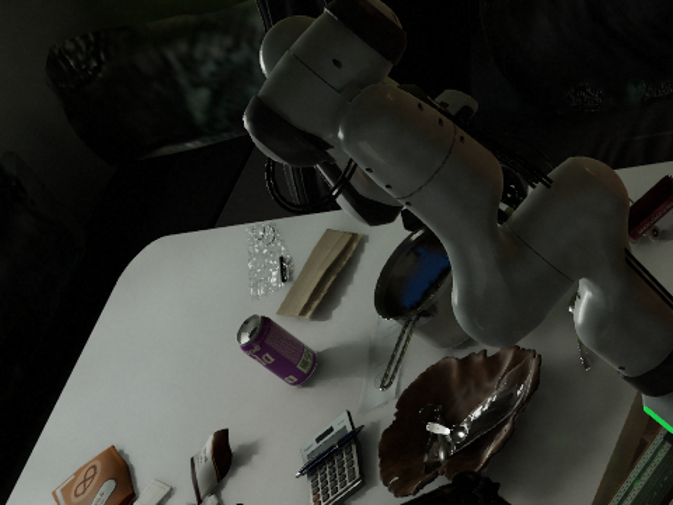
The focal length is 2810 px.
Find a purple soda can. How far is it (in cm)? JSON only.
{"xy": [260, 345], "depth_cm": 430.2}
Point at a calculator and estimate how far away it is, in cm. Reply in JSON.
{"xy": [335, 472], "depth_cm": 412.0}
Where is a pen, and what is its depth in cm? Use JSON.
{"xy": [304, 469], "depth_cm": 416.1}
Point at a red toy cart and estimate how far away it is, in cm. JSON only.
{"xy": [670, 198], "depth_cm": 384.9}
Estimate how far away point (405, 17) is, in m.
4.695
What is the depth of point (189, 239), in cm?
491.7
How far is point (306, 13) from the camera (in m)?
4.756
